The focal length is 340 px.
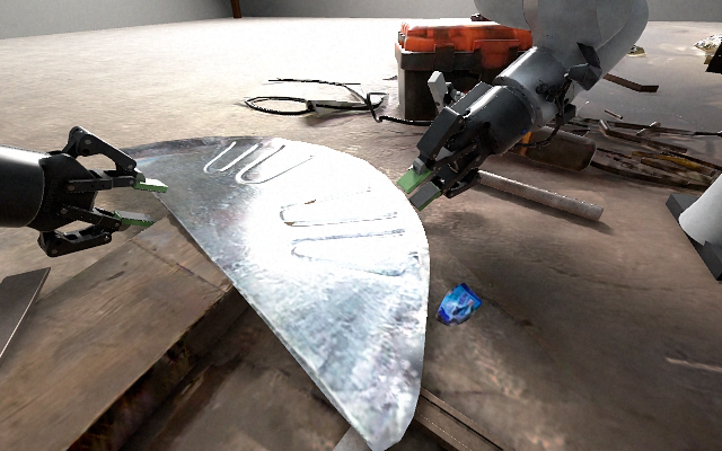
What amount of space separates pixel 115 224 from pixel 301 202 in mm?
213

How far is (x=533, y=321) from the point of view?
12.77 inches

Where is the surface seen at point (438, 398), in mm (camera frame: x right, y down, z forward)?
(57, 127, 253)

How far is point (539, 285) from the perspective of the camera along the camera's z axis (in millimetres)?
364

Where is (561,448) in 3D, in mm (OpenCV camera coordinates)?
(137, 152, 235)

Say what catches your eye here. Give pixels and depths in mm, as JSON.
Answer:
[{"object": "small blue fragment", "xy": [463, 298], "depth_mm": 345}, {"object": "half round metal sheet", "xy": [314, 286], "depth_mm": 319}]

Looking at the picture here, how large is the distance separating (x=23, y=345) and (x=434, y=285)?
1.159 ft

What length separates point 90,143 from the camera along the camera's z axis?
342 millimetres

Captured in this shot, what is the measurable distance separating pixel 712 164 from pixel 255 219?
723mm

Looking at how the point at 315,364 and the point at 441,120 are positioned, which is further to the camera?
the point at 441,120

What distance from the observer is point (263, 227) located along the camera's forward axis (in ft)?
1.279

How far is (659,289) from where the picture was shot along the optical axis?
0.358m

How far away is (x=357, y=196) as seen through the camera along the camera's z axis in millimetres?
453

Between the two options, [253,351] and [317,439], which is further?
[253,351]

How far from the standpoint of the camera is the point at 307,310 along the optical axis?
0.973 ft

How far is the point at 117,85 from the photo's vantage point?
3.924 ft

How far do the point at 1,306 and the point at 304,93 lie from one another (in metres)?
0.926

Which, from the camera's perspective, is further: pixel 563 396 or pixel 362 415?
pixel 563 396
